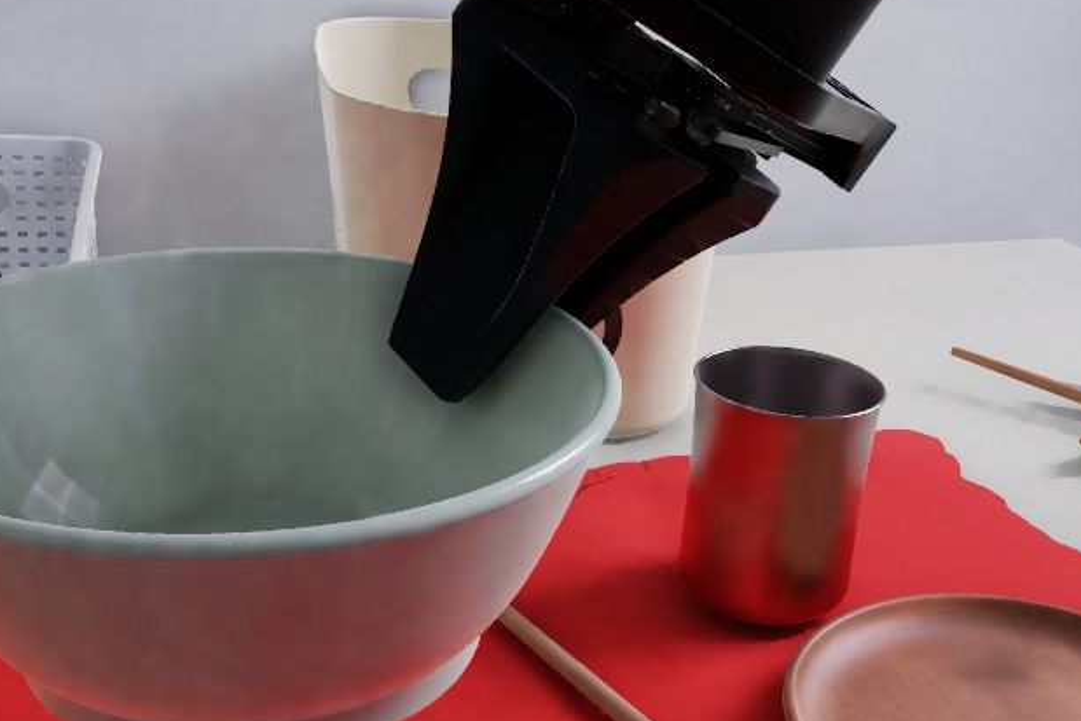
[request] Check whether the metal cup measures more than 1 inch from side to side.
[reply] Yes
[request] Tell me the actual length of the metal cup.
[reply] ~4.0 inches
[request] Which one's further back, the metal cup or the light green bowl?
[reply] The metal cup
